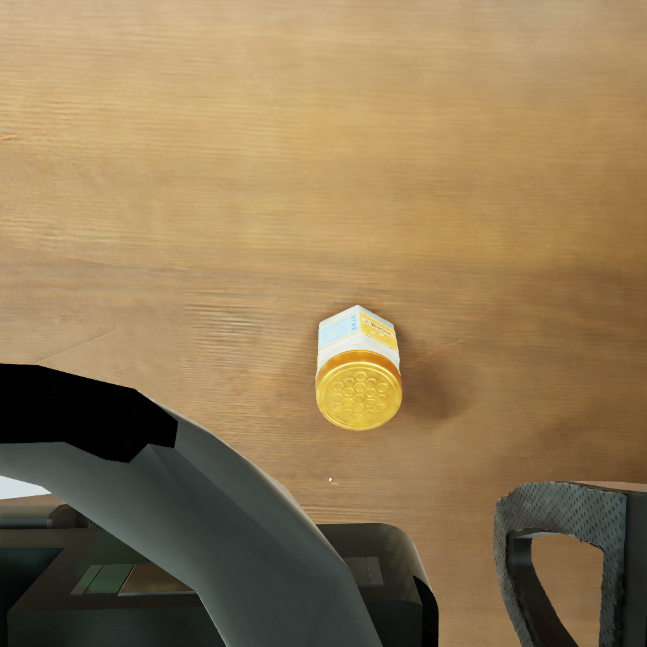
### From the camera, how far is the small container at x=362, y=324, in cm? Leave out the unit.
28.2

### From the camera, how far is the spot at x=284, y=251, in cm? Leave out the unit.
28.7

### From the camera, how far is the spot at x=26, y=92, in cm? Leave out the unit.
25.3

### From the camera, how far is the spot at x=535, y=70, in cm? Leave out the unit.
24.6

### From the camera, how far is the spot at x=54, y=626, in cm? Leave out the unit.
6.1

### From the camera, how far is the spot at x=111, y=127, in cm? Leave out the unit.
25.9

